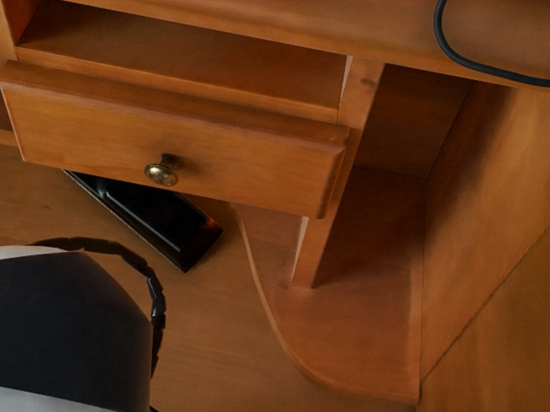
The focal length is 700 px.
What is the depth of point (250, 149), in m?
0.417
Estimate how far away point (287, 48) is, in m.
0.435
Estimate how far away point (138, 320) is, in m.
0.223
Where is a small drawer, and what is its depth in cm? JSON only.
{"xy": [296, 154], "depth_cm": 41.4}
